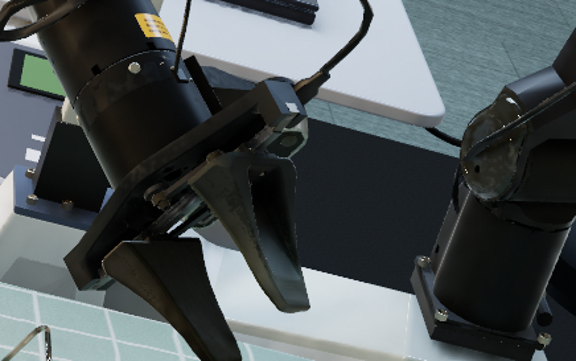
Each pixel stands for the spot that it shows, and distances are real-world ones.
[request] Work out how far pixel [151, 282] is from pixel [11, 45].
[reply] Around 68 centimetres.
[request] distance from camera to pixel [282, 318]?
[reply] 168 centimetres, roughly.
[request] Camera-to-pixel [115, 262] range?
[reply] It's about 110 centimetres away.
[request] So which is further, pixel [507, 311] or pixel [151, 282]?
[reply] Pixel [507, 311] is the farther one.
[request] Are the camera and pixel [11, 45] less than 300 centimetres apart? Reply YES or NO.
[reply] YES
